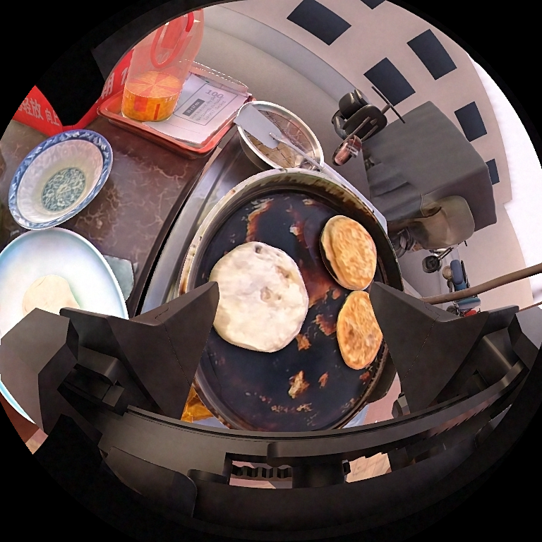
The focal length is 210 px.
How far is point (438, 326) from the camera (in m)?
0.055
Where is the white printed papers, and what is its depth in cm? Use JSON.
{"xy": [199, 119], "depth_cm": 34.4}
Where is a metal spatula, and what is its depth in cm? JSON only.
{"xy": [271, 134], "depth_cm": 37.3}
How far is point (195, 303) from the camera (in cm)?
8.3
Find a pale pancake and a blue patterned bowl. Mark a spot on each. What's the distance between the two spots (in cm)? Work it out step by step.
Pale pancake: pixel (265, 281), depth ≈ 32.0 cm
Blue patterned bowl: pixel (63, 193), depth ≈ 18.1 cm
Difference in the image plane ≈ 32.8 cm
Depth difference = 32.0 − 18.1 = 13.9 cm
Distance = √(difference in the image plane² + depth difference²) = √(32.8² + 13.9²) = 35.6 cm
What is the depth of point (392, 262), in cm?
49.7
